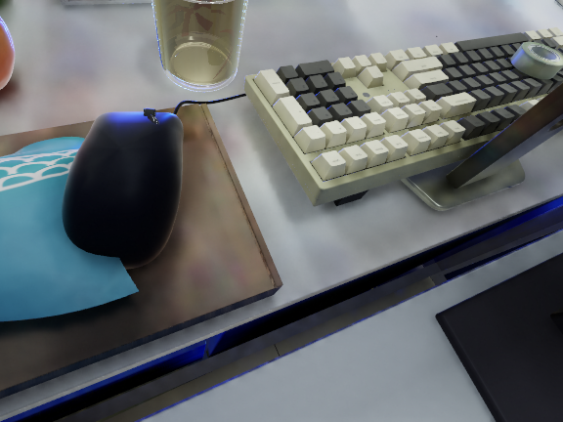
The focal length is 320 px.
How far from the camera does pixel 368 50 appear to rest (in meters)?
0.394

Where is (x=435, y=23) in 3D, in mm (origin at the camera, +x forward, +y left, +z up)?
(453, -208, 256)

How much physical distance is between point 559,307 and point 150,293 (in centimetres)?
31.7

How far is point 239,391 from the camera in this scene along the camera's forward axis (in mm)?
202

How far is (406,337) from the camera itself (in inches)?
9.58

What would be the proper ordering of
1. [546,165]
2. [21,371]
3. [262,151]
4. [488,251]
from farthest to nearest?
[488,251] → [546,165] → [262,151] → [21,371]

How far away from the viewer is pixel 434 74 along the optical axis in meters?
0.318

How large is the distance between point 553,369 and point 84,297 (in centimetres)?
32.1

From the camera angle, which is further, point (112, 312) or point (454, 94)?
point (454, 94)

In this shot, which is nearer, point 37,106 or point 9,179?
point 9,179

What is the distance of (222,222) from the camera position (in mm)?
217

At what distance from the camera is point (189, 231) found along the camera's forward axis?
0.684 feet

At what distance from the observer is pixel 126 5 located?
0.337 metres

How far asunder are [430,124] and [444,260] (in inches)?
35.51

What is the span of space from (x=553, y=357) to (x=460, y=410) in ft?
0.290

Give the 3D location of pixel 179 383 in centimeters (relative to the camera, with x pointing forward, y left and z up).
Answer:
(76.9, 25.3, -42.3)

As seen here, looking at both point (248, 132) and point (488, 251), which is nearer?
point (248, 132)

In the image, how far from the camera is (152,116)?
7.33 inches

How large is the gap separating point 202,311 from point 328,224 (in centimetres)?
13.0

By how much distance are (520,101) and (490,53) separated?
2.72 inches

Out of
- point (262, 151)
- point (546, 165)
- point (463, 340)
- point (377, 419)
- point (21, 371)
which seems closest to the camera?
point (21, 371)

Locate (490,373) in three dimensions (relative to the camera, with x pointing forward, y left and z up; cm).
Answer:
(23.7, -14.6, -11.5)

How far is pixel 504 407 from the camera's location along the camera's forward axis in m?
0.228
